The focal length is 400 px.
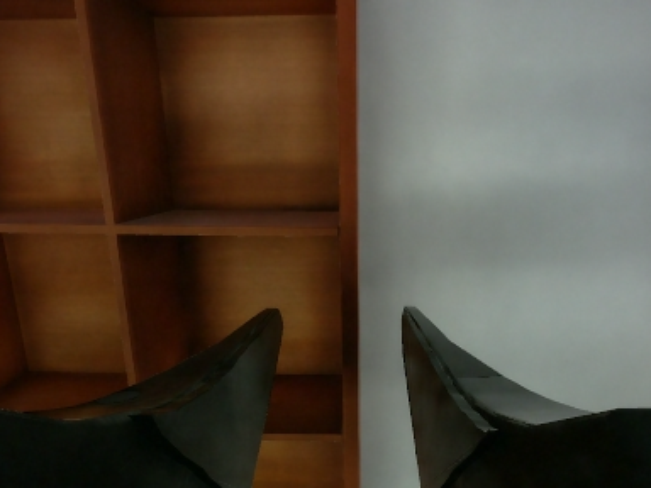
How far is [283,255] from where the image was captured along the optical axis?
191mm

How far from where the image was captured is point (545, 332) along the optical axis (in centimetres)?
19.8

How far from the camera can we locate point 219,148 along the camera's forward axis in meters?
0.184

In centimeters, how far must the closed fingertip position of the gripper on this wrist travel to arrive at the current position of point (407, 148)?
8.5

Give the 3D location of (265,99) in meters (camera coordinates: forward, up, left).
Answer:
(0.177, 0.063, 0.026)

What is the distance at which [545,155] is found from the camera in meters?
0.180

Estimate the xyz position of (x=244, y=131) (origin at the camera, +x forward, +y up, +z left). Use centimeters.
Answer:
(18.1, 5.0, 3.5)

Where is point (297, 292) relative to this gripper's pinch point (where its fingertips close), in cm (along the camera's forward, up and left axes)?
(5.1, -0.3, 1.9)

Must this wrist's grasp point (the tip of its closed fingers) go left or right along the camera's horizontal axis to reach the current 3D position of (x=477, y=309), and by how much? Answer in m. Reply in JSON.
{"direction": "right", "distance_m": 0.072}

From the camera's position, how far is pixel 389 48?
0.178m

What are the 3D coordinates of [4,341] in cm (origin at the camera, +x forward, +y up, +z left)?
(20.3, -4.6, 15.1)

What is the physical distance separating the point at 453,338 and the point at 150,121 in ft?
0.569

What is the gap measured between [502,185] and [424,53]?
71 millimetres

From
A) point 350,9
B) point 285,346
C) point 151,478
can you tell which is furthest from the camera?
point 285,346

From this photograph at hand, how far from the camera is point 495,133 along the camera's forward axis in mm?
181

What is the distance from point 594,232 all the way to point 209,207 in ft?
0.605

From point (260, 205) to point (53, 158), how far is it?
95mm

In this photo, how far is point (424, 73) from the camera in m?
0.179

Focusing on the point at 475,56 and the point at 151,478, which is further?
the point at 475,56

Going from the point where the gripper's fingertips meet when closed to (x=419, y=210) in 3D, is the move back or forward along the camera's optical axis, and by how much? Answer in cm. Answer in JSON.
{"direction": "forward", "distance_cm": 4.9}

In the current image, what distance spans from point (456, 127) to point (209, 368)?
150 mm

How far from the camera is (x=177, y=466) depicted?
7.7cm

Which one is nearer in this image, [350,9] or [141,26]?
[350,9]

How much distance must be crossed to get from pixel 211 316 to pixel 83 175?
8.6cm

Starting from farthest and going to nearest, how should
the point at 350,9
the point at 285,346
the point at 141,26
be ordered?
the point at 285,346 → the point at 141,26 → the point at 350,9

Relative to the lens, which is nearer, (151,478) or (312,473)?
(151,478)

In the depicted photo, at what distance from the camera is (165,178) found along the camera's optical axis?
184 mm
